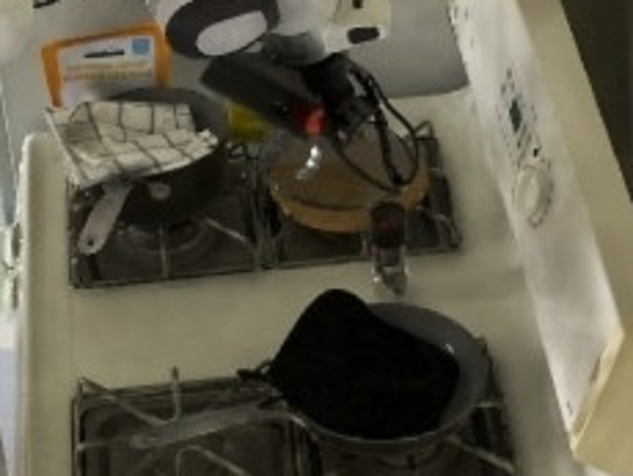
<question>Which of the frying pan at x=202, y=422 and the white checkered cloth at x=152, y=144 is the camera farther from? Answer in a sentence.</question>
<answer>For the frying pan at x=202, y=422 versus the white checkered cloth at x=152, y=144, the deeper object is the white checkered cloth.</answer>
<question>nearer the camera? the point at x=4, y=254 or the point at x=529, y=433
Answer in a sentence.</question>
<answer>Of the point at x=529, y=433 and the point at x=4, y=254, the one nearer the lens is the point at x=529, y=433.</answer>
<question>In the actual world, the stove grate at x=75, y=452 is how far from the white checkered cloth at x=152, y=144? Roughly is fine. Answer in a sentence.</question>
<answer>The stove grate at x=75, y=452 and the white checkered cloth at x=152, y=144 sit about 0.4 m from each other.</answer>
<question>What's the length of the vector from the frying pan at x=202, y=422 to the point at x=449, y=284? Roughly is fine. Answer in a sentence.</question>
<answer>From the frying pan at x=202, y=422 to the point at x=449, y=284 it is 0.4 m.</answer>
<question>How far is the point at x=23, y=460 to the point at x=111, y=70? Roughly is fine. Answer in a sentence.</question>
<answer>The Euclidean distance from the point at x=23, y=460 to the point at x=111, y=70 measures 0.5 m.</answer>
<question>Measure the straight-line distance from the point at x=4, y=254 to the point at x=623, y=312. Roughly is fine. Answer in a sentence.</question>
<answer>The point at x=4, y=254 and the point at x=623, y=312 are 0.9 m apart.</answer>
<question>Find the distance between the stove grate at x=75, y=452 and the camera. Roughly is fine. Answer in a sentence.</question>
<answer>From the lens, the stove grate at x=75, y=452 is about 2.2 m away.</answer>
